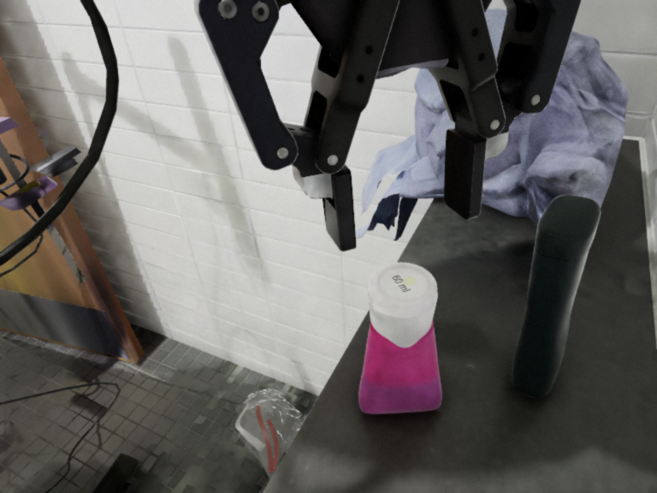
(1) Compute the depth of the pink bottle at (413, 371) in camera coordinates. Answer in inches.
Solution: Its depth is about 10.5 inches.
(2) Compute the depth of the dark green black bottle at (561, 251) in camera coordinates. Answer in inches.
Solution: Its depth is about 8.8 inches.
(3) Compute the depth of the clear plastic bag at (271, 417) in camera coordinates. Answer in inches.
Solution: Its depth is about 47.3 inches.
